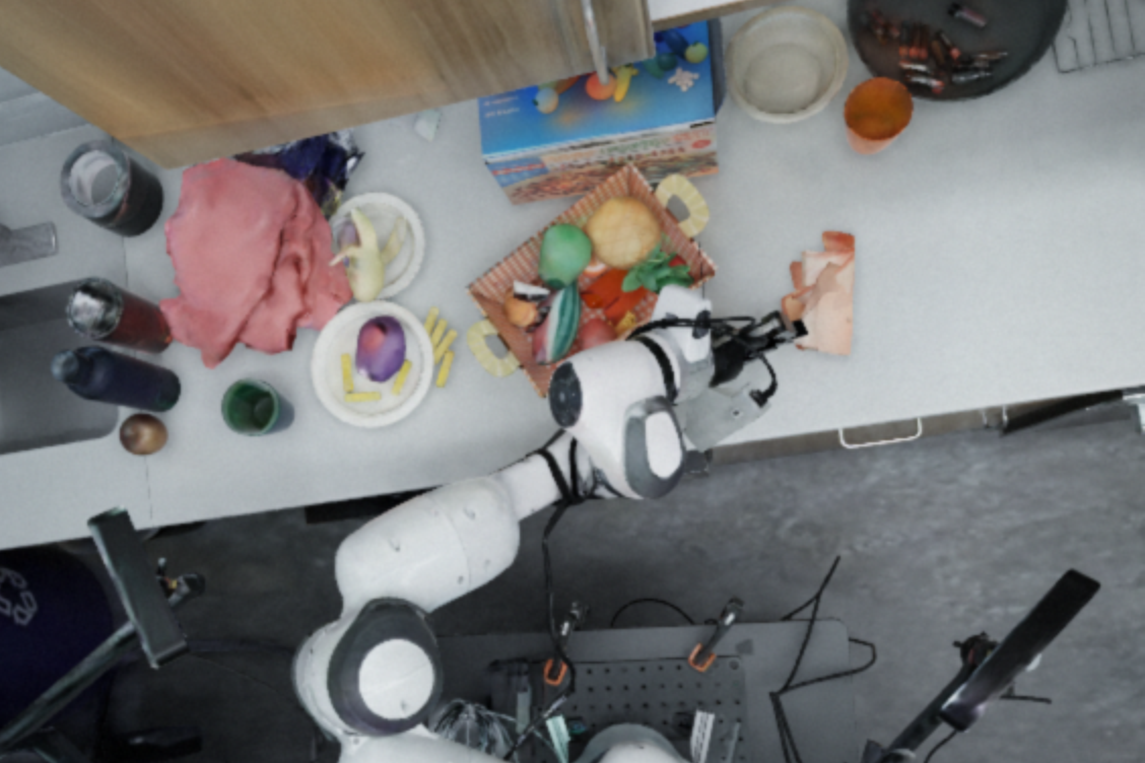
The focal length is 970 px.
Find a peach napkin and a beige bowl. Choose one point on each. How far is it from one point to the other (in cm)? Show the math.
Peach napkin: at (815, 281), depth ≈ 124.4 cm
Beige bowl: at (768, 74), depth ≈ 127.3 cm
Gap across the image ≈ 28.2 cm
Depth gap = 127.3 − 124.4 = 2.9 cm
Total distance = √(gap across the image² + depth gap²) = √(28.2² + 2.9²) = 28.3 cm
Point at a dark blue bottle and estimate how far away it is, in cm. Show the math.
Location: (147, 380)
Edge pixels: (120, 405), (131, 357)
Apparent size = √((131 − 120)² + (405 − 357)²) = 49 px
Real size ≈ 6.8 cm
Depth = focal length × real size ÷ apparent size = 970 × 6.8 ÷ 49 = 134.6 cm
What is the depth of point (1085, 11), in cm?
119.1
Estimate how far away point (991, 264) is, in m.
1.204
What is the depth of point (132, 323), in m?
1.351
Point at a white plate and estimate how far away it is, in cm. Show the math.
Location: (392, 410)
Edge pixels: (327, 409), (417, 318)
Apparent size = √((417 − 327)² + (409 − 318)²) = 128 px
Real size ≈ 18.2 cm
Depth = focal length × real size ÷ apparent size = 970 × 18.2 ÷ 128 = 137.9 cm
